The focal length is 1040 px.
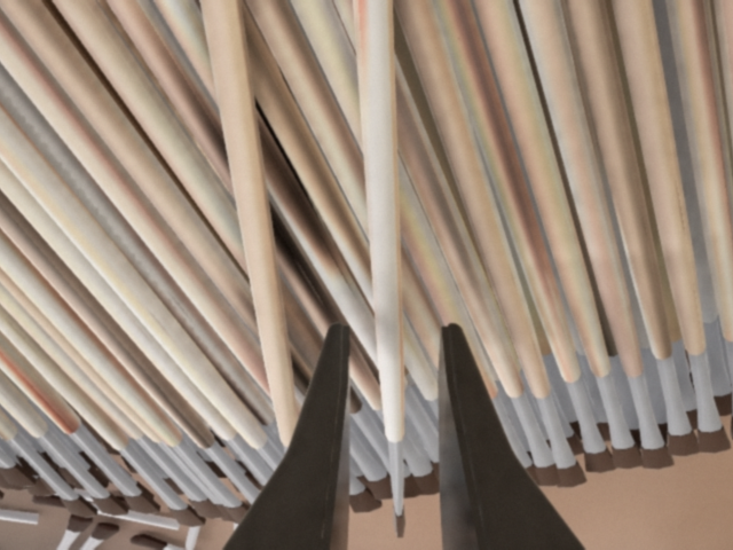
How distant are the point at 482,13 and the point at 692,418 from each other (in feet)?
0.44

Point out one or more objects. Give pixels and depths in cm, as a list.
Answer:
- thin beige stick (378, 53): 11.6 cm

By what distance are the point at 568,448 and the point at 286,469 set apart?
9.1 centimetres

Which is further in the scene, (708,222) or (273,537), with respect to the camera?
(708,222)

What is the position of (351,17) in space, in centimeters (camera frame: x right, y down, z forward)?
(-0.2, -2.9, 11.7)

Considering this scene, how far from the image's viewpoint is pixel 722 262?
16.0cm

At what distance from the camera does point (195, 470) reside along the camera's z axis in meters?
0.21

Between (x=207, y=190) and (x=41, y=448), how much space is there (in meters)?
0.14

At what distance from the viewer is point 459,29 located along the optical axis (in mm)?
121

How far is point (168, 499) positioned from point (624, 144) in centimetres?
13.4

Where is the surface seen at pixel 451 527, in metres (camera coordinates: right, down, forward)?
(0.012, 0.035, 0.145)

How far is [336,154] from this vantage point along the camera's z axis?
134 mm

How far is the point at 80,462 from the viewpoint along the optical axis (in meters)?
0.22

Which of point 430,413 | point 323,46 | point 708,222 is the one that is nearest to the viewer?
point 323,46

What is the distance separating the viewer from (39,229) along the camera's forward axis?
14.2 centimetres

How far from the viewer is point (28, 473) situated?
22.5cm

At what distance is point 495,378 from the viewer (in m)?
0.19

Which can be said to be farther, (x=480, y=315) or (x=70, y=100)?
(x=480, y=315)
